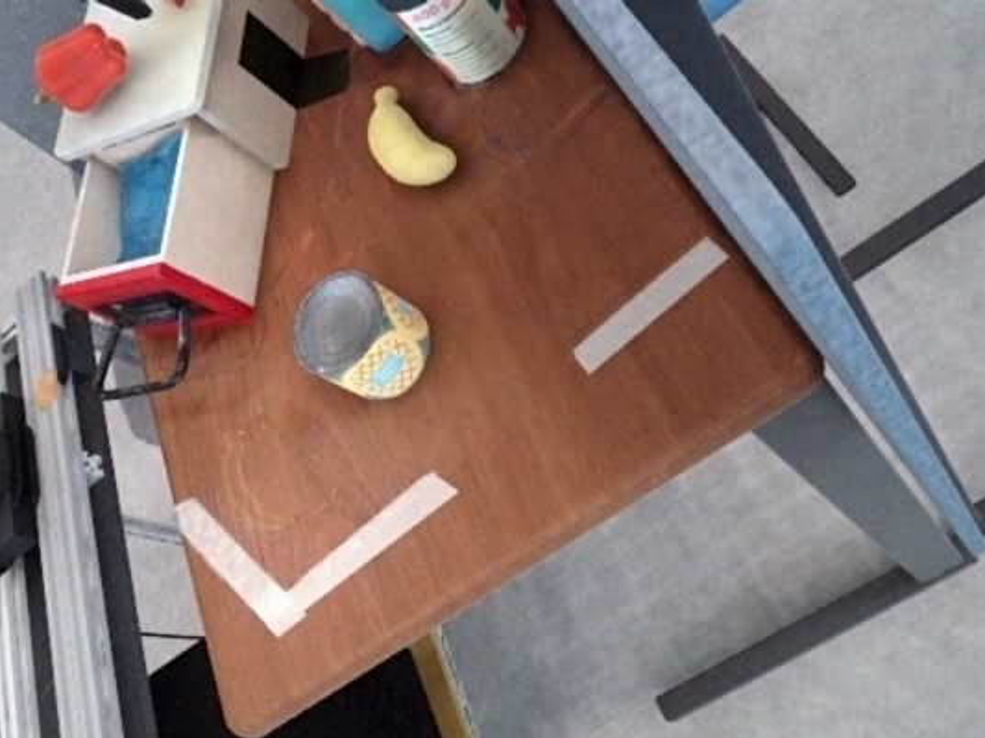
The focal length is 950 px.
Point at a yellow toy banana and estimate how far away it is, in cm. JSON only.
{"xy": [431, 163], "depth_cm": 59.3}
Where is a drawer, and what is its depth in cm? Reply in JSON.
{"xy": [230, 241], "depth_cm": 66.7}
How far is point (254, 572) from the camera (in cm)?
60.3
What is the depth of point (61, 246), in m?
2.128
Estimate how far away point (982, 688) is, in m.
0.925
